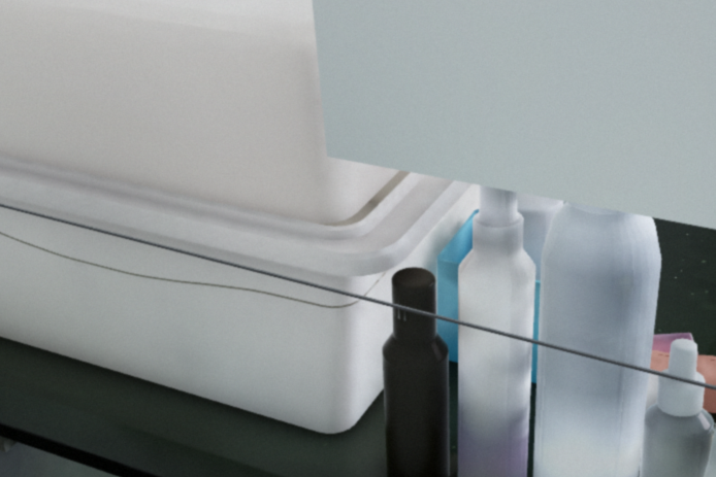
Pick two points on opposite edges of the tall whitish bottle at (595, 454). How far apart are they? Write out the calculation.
Physical size ≈ 5.1 cm
Edge pixels: (534, 448), (639, 460)
Apparent size = √((639 − 534)² + (460 − 448)²) = 106 px
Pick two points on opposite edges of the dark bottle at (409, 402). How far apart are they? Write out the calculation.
Physical size ≈ 3.4 cm
Edge pixels: (384, 403), (448, 402)
Apparent size = √((448 − 384)² + (403 − 402)²) = 64 px
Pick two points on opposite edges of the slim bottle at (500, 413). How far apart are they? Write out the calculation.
Physical size ≈ 3.7 cm
Edge pixels: (458, 413), (529, 413)
Apparent size = 529 − 458 = 71 px
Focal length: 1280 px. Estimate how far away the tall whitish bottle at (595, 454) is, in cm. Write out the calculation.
Distance = focal length × physical size ÷ apparent size = 1280 × 5.1 ÷ 106 = 61.6 cm
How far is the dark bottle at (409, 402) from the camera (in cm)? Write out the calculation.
Distance = focal length × physical size ÷ apparent size = 1280 × 3.4 ÷ 64 = 68.0 cm
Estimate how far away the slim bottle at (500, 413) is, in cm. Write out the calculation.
Distance = focal length × physical size ÷ apparent size = 1280 × 3.7 ÷ 71 = 66.7 cm
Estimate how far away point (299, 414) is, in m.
0.752
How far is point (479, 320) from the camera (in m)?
0.634
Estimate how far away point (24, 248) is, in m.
0.788
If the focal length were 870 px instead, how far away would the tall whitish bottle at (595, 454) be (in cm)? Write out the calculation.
Distance = focal length × physical size ÷ apparent size = 870 × 5.1 ÷ 106 = 41.9 cm
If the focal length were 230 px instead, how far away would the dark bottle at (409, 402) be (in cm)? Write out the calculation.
Distance = focal length × physical size ÷ apparent size = 230 × 3.4 ÷ 64 = 12.2 cm
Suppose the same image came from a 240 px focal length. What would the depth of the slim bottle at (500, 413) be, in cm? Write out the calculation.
Distance = focal length × physical size ÷ apparent size = 240 × 3.7 ÷ 71 = 12.5 cm
